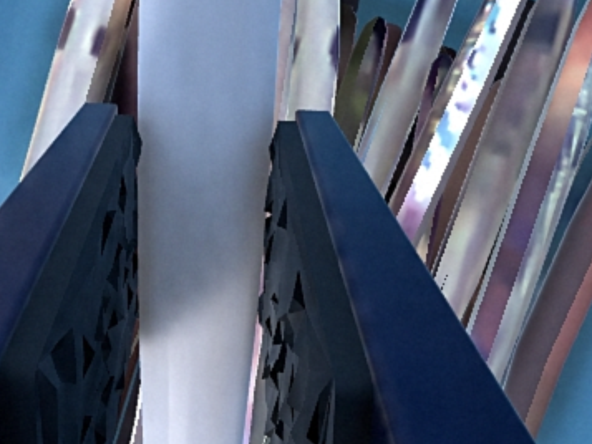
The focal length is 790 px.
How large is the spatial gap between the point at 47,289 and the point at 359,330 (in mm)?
19

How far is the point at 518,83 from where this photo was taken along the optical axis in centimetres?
17.4

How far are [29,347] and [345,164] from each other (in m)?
0.037

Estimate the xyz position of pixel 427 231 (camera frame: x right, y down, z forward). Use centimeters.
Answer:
(2.8, 0.2, 17.8)

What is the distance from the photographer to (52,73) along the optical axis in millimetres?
166

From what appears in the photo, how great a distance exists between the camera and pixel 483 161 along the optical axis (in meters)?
0.174

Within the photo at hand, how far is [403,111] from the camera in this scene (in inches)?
7.08

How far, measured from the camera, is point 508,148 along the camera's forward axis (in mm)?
173

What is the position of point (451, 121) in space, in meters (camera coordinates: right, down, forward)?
(0.031, -0.020, 0.168)

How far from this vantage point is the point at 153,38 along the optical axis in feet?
0.272

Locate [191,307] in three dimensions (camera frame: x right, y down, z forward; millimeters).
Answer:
(-11, 9, 85)

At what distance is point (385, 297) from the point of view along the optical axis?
0.048 meters

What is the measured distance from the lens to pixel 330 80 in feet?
0.555

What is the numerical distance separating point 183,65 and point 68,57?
3.58 inches

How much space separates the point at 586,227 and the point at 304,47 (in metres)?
0.067

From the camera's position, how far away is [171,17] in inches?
3.23
